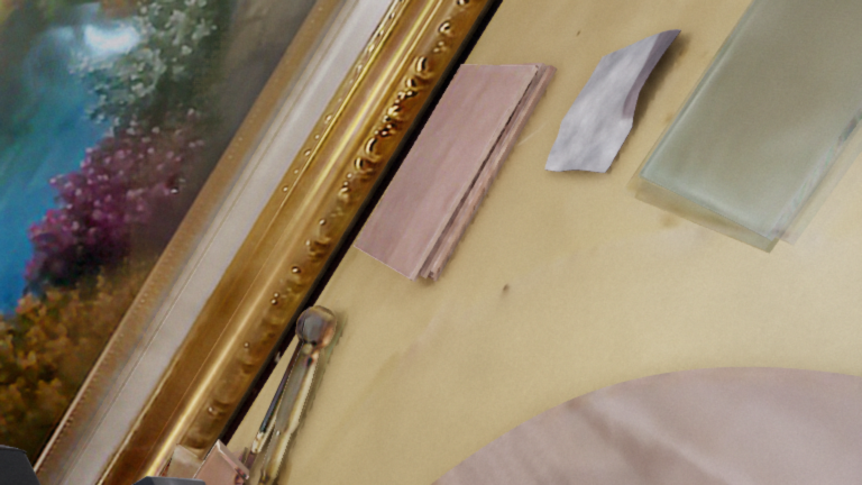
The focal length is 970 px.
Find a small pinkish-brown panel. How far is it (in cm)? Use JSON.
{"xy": [404, 211], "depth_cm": 74.9}
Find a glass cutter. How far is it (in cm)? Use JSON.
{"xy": [312, 347], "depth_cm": 76.5}
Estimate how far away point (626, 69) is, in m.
0.615
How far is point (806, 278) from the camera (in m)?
0.415
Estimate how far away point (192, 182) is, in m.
0.843
